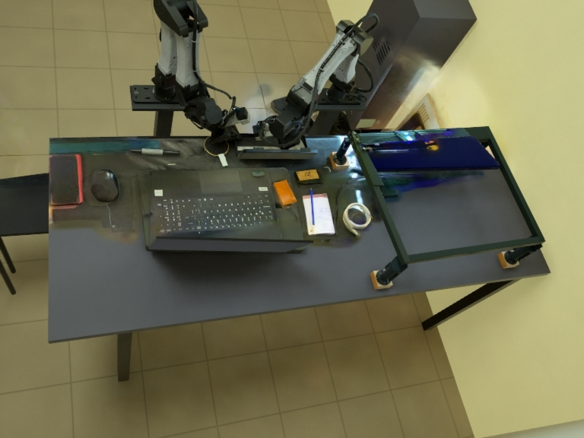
nearer to lens (the black laptop stand near 289,223 / pixel 347,105): the black laptop stand near 289,223
measured depth of the long teal strip near 146,145: 5.4 ft
farthest of the white paper notepad near 327,226 and pixel 201,27: the white paper notepad near 327,226
the flat grey case near 297,154 depth (from camera): 5.6 ft
